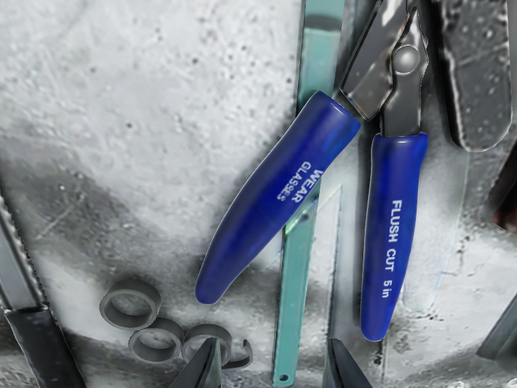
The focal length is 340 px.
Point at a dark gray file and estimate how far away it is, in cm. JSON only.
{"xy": [484, 54], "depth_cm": 10.3}
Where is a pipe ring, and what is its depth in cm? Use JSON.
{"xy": [136, 322], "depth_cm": 14.2}
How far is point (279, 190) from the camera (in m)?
0.110
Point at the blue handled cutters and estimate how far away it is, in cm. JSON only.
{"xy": [382, 62], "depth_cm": 10.0}
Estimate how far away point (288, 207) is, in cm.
11.4
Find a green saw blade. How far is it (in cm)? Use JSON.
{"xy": [286, 327], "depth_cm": 15.0}
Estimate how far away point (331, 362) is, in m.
0.086
